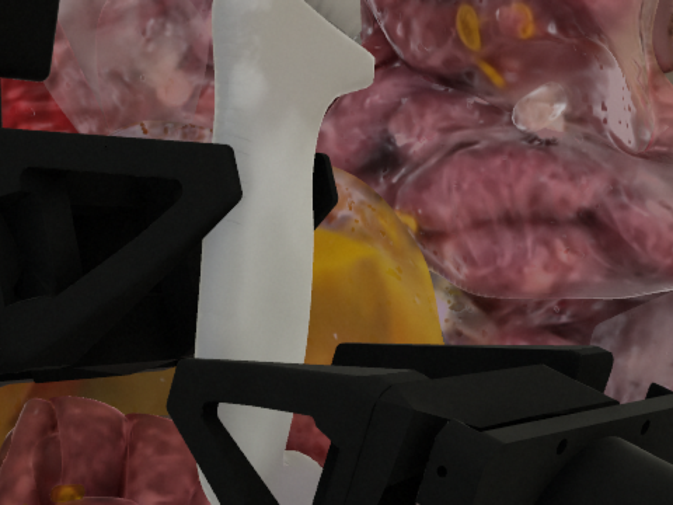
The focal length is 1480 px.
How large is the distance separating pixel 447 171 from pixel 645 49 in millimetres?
119

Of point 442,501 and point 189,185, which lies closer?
point 442,501

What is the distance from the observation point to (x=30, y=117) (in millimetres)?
835

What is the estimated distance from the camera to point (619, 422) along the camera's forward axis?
34.2cm

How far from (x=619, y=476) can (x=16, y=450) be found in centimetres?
46.4

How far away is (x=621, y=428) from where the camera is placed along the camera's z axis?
13.56 inches

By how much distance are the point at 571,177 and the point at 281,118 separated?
40.8 cm

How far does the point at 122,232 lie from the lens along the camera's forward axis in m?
0.475

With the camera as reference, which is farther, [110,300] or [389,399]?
[110,300]

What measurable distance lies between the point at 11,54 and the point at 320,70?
0.121m

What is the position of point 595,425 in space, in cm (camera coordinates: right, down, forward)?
(5.8, 3.9, 33.3)

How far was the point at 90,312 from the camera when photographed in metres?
0.388

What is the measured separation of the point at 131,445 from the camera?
0.721 meters

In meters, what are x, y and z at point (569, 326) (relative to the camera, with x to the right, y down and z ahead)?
(0.127, 0.040, 0.807)

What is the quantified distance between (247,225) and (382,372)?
0.234 feet

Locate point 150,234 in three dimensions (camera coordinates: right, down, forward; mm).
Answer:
(-48, -5, 384)

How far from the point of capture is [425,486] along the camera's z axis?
12.14 inches

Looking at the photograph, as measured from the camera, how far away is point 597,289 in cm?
77.7

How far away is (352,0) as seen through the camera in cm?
41.0

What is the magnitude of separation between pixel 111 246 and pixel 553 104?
348 millimetres

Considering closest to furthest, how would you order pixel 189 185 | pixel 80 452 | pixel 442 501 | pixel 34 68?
pixel 442 501, pixel 189 185, pixel 34 68, pixel 80 452

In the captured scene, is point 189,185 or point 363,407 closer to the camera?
point 363,407

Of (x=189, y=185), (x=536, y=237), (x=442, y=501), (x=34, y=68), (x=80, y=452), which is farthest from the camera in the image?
(x=536, y=237)
